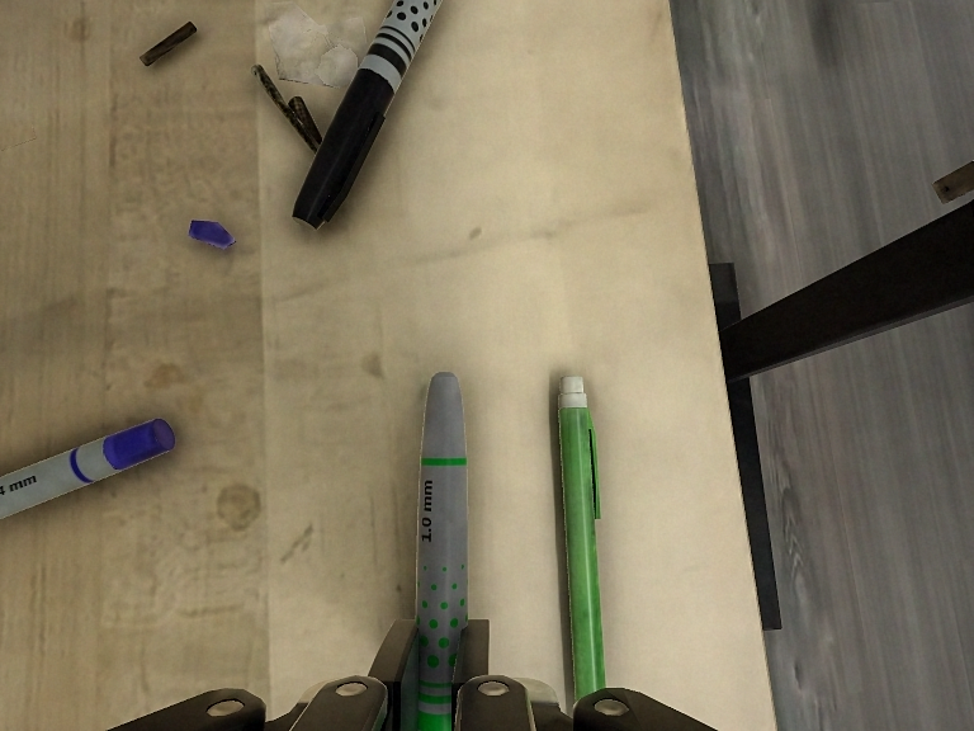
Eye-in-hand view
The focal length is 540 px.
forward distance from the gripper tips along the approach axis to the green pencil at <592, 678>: 0.9 cm
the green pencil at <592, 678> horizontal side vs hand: Right
